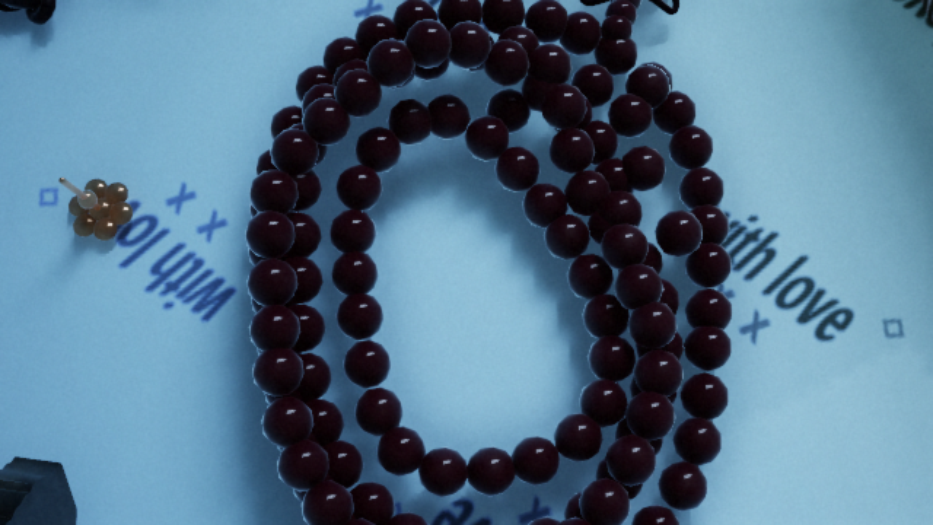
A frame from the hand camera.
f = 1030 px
[request] Give the horizontal offset in the image from the fingertips to the spot at (x=681, y=264).
[reply] Maybe 25 mm to the right.
[request] What's the left-right and up-down distance between where the gripper is pointing and the dark red bead strand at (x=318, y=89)?
[reply] 21 mm to the left and 14 mm up to line up with the dark red bead strand.
[request] The spot at (x=687, y=471) or the stud earring — which is the hand nearer to?
[reply] I'd say the spot at (x=687, y=471).
